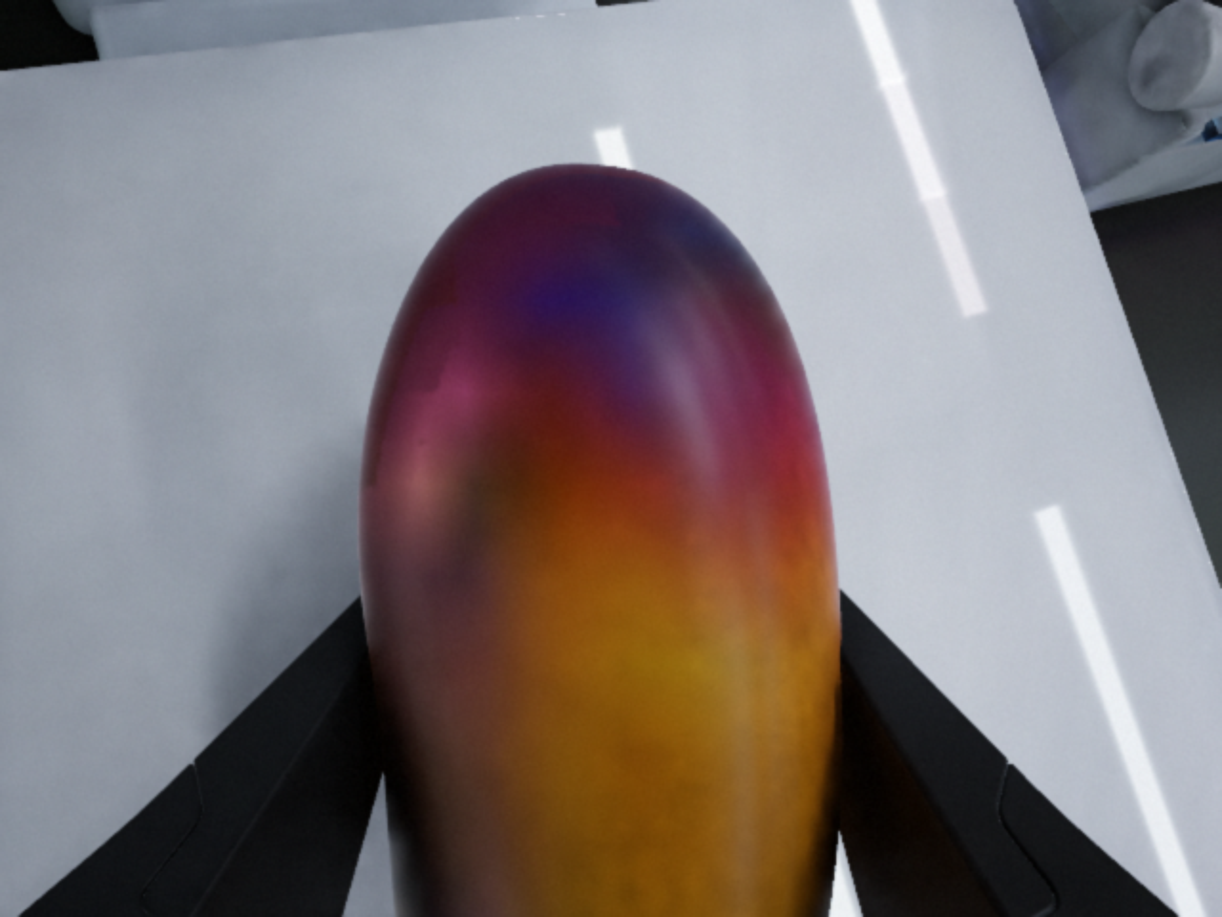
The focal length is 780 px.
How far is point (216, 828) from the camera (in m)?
0.07
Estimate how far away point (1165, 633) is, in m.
0.22
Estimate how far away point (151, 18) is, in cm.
25.5
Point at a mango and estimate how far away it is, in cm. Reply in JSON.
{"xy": [671, 423], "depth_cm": 8.5}
